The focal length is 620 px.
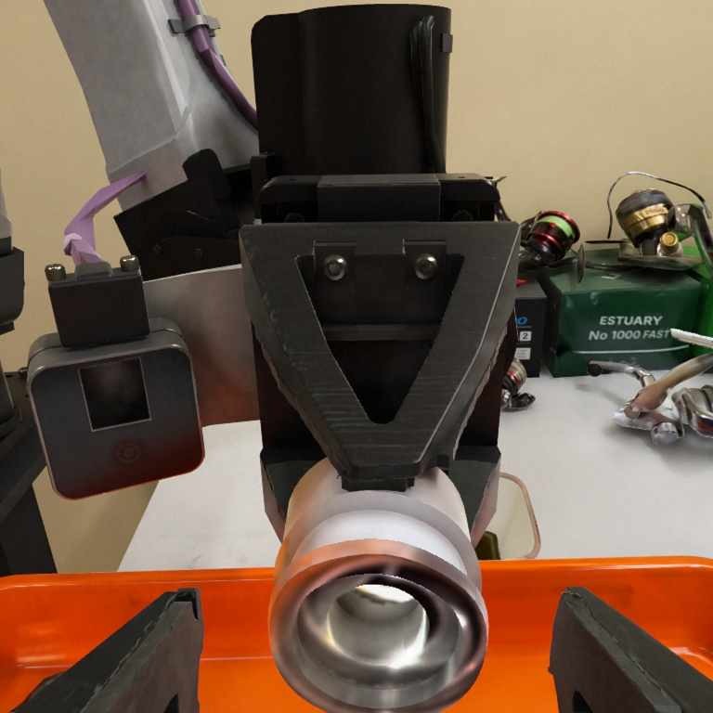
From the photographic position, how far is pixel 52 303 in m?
0.155

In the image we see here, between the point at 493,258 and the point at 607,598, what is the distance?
9.44 inches

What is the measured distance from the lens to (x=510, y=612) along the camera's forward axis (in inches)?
12.18

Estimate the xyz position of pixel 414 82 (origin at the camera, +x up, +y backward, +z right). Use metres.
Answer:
(0.095, -0.214, 0.020)

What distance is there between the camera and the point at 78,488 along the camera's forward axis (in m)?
0.169

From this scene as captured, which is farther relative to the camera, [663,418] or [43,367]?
[663,418]

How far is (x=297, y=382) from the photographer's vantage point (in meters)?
0.115

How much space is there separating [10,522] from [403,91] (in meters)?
0.436

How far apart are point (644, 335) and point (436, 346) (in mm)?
543

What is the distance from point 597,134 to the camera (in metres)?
0.678

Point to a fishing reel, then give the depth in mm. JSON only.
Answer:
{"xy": [659, 413], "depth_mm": 490}

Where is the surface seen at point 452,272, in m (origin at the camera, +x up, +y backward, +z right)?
(0.019, -0.142, 0.022)

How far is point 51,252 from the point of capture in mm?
717

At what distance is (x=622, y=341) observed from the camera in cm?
59.6

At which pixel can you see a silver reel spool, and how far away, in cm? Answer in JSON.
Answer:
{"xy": [408, 576], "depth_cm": 8.3}

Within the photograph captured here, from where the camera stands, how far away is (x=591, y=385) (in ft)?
1.932

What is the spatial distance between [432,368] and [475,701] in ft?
0.786

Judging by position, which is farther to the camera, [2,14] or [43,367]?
[2,14]

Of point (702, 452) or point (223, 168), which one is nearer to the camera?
point (223, 168)
